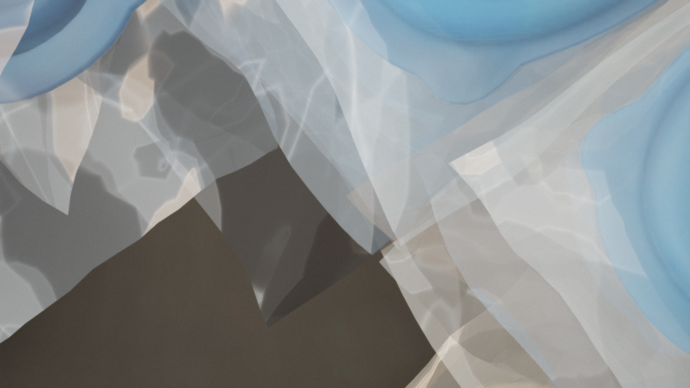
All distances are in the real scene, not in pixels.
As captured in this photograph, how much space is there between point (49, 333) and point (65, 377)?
17 mm

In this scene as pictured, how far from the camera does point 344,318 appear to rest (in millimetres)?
257

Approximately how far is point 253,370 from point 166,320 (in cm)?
3.7

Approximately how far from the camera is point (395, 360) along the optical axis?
257 millimetres

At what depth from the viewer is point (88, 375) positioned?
26.4 cm

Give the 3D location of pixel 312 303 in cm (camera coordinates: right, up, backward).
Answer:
(-1.2, -3.9, -25.7)

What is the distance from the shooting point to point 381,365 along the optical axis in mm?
258

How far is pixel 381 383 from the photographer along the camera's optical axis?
0.847 feet

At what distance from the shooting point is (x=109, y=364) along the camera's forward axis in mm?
263

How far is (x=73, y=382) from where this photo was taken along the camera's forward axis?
26.4 centimetres

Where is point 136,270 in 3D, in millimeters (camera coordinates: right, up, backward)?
(-75, -28, -259)

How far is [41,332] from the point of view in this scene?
0.263m

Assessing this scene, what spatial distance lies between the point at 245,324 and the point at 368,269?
49 mm

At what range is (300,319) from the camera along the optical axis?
258 mm

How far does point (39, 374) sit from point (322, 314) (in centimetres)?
10.8

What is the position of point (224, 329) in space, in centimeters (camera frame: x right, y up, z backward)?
(-4.4, -4.9, -25.9)

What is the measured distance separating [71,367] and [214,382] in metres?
0.053
